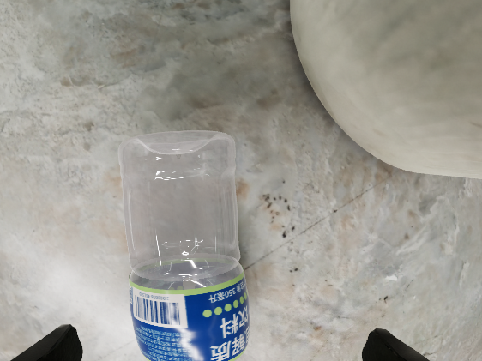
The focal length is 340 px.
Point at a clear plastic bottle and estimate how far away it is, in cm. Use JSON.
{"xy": [184, 297], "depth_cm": 14.2}
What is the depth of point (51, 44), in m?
0.209
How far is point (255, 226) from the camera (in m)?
0.212
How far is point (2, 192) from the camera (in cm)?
19.7
